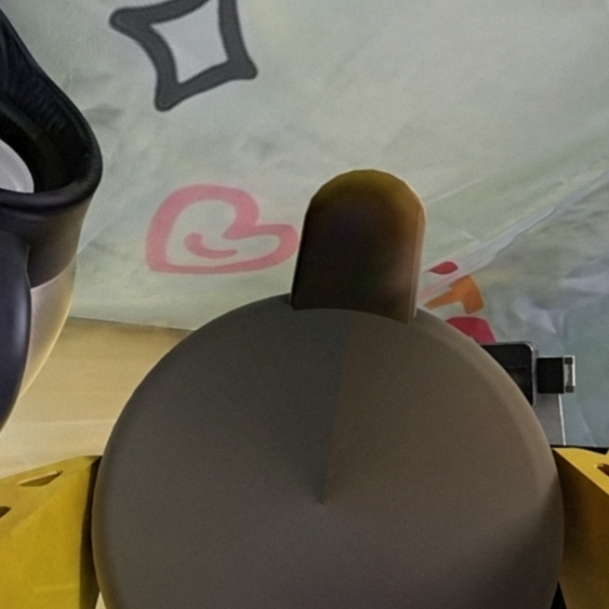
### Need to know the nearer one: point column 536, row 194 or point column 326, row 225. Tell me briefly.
Point column 326, row 225 is closer.

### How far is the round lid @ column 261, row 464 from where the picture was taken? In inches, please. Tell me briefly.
Maybe 3.3 inches.

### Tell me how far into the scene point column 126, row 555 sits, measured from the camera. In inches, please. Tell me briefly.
Point column 126, row 555 sits about 3.1 inches away.

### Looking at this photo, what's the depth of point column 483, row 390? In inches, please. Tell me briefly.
3.3 inches or so.

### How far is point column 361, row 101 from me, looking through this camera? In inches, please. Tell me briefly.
The camera is 12.1 inches from point column 361, row 101.

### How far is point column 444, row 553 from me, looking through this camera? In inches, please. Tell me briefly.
About 3.0 inches from the camera.

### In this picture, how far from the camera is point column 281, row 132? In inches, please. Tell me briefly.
Close to 12.5 inches.

